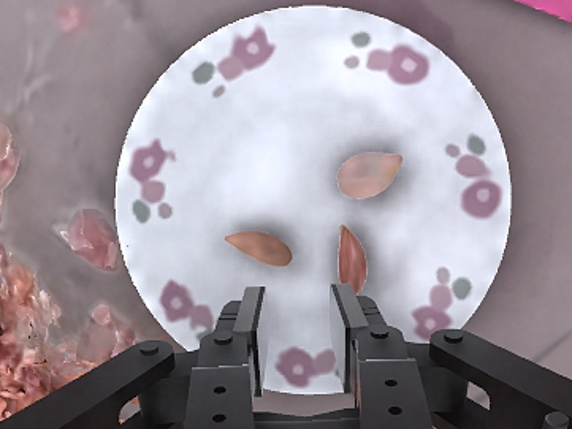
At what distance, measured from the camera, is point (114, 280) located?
20.0 centimetres

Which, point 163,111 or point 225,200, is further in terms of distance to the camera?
point 225,200

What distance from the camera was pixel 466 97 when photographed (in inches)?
6.10

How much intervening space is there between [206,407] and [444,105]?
136mm

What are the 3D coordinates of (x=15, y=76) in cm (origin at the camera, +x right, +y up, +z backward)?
(-12.9, 6.4, -18.0)

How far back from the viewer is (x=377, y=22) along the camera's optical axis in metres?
0.150

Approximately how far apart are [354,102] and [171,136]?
0.072m

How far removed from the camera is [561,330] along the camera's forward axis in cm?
19.9

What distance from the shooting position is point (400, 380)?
0.269 feet

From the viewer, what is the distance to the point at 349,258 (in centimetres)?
17.8

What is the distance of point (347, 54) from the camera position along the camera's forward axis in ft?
0.525

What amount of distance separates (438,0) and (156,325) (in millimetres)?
193

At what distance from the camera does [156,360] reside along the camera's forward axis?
0.335ft

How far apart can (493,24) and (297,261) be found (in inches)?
5.28

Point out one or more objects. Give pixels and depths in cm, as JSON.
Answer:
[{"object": "reddish garlic clove", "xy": [355, 273], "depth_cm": 17.8}]

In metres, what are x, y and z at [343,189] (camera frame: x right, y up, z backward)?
(0.022, 0.010, -0.170)
